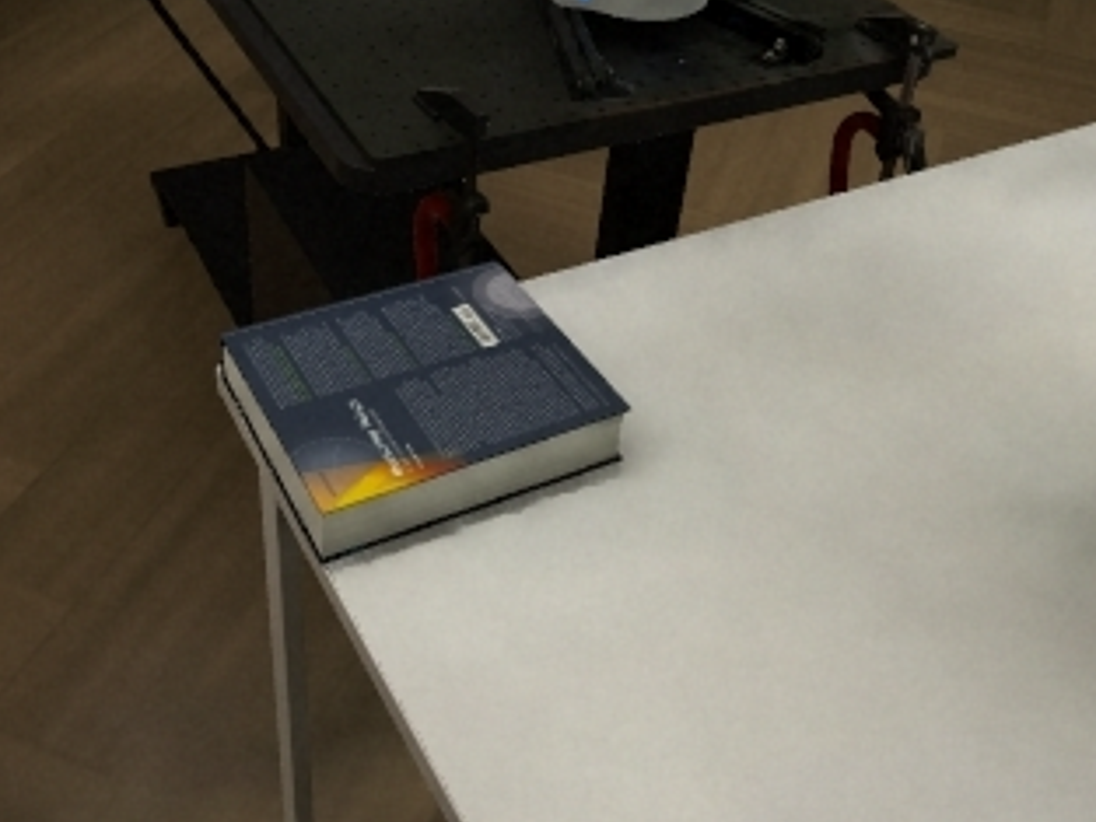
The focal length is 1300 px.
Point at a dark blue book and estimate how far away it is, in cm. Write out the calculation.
Position in the image: (442, 369)
Endpoints: (262, 452), (573, 344)
Apparent size = √((573 − 262)² + (452 − 344)²) = 329 px
Real size ≈ 24.2 cm
Depth = focal length × real size / apparent size = 1300 × 24.2 / 329 = 95.6 cm
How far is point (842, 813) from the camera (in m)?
0.738
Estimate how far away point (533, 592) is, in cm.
85.1
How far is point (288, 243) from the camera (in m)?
1.622
